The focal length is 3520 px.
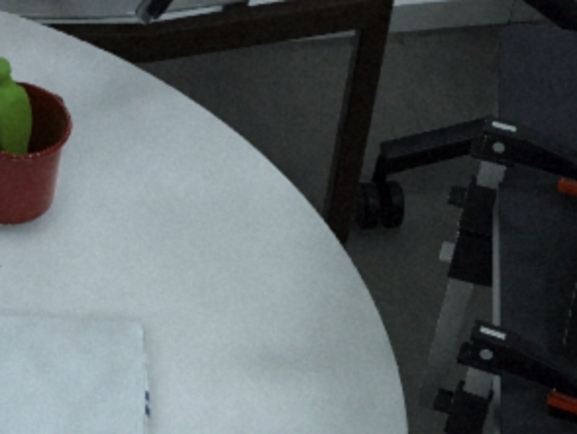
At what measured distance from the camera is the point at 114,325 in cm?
269.7

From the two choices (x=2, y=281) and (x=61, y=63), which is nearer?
(x=2, y=281)

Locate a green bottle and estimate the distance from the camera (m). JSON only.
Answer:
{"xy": [10, 99], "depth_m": 2.741}

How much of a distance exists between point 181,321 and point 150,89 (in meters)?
0.265

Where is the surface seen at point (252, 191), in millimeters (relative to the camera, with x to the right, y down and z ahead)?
(-29, -21, 2853)

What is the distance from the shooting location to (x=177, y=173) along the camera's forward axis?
112.36 inches

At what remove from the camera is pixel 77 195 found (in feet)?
9.243

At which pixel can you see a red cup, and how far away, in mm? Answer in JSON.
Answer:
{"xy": [4, 203], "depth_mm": 2755}

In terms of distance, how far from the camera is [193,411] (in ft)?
8.757

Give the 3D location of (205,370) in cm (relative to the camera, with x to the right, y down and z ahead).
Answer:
(-6.4, 11.7, 270.2)

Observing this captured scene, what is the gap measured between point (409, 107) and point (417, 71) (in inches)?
2.54

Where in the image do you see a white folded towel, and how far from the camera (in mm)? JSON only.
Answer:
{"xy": [85, 395], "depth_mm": 2638}

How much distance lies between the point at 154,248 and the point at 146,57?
28.77 inches

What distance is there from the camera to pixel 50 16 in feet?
11.284

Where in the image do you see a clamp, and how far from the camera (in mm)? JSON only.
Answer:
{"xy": [466, 423], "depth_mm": 2443}

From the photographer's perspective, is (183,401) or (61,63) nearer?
(183,401)

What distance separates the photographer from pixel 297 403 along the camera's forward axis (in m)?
2.692

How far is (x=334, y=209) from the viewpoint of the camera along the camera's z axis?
3843mm

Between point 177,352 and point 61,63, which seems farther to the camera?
point 61,63

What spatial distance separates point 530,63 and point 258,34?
0.869 metres

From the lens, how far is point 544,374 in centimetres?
239.3
